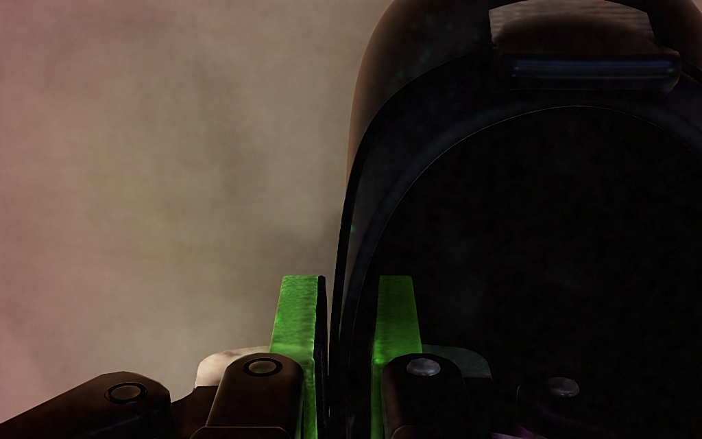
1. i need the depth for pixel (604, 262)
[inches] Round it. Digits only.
7
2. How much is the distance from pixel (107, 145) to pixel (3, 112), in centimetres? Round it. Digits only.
3
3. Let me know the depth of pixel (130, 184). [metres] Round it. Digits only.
0.27
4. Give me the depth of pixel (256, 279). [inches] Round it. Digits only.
11
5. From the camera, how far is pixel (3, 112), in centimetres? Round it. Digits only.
26
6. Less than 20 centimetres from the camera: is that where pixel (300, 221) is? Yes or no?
No.
